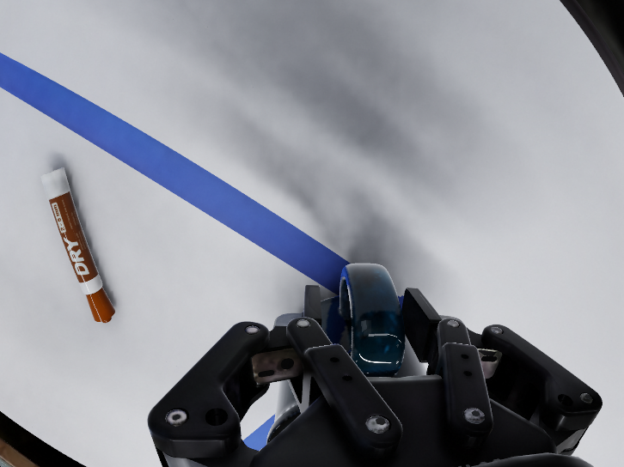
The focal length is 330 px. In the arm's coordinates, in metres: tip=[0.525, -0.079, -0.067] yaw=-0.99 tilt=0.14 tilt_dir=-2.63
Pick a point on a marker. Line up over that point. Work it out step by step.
Marker: at (83, 275)
Where the gripper would land: (355, 282)
Offset right in the picture ≈ -0.184 m
Offset up in the picture ≈ -0.006 m, ignoring height (the point only appears above the landing spot because of the viewpoint)
Picture right, in the arm's axes = (cos(yaw), sin(yaw)) = (cos(-0.99), sin(-0.99)) = (0.549, -0.836)
Picture up, in the arm's axes = (-sin(yaw), cos(yaw)) = (0.836, 0.549)
Move = offset right * picture right + offset up * picture up = -0.184 * (0.549, -0.836) + (-0.006) * (0.836, 0.549) = (-0.106, 0.151) m
Target = tip + move = (0.525, -0.079) + (-0.106, 0.151) = (0.419, 0.072) m
Length of the move = sqrt((-0.106)^2 + 0.151^2) = 0.184 m
Lined up already (within 0.02 m)? 0.184 >= 0.02, so no
